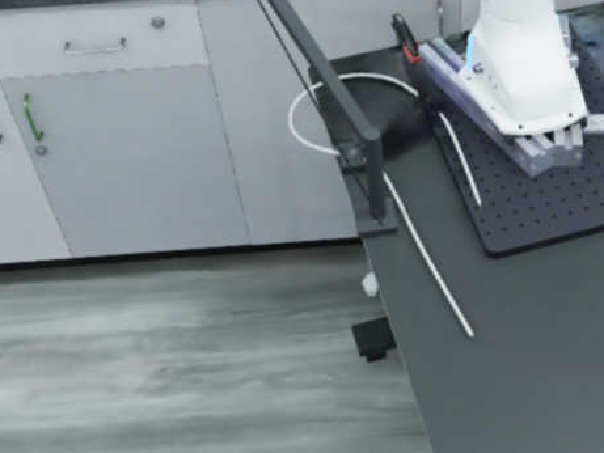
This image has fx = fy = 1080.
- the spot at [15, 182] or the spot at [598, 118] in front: The spot at [598, 118].
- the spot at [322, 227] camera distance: 243 cm.
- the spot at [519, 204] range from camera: 156 cm.
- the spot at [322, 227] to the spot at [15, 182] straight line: 66 cm.
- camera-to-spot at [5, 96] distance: 214 cm.
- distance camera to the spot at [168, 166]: 228 cm.
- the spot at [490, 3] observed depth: 155 cm.
